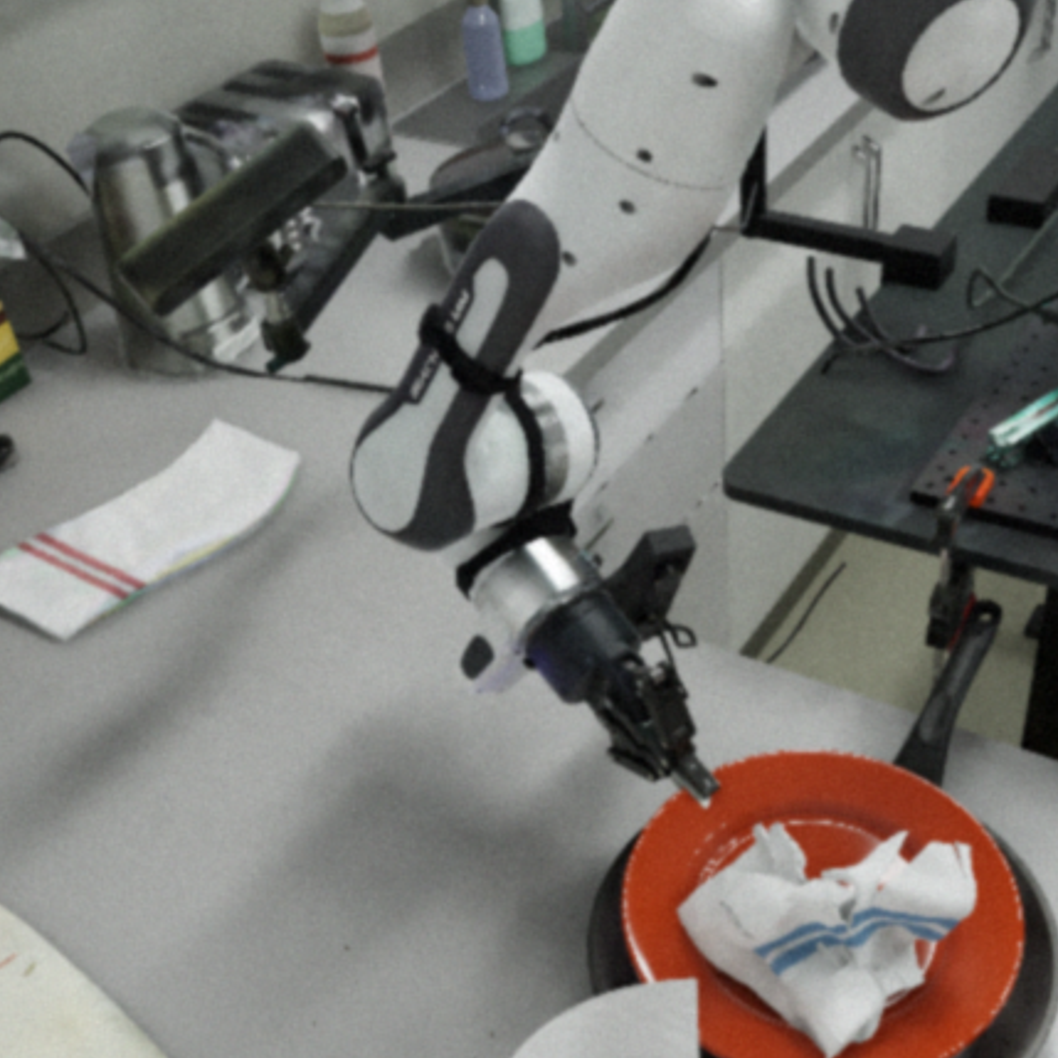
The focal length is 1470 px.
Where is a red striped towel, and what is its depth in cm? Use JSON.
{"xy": [233, 504], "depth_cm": 148.8}
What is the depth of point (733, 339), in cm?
208.8
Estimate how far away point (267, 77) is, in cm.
189.4
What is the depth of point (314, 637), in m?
1.342
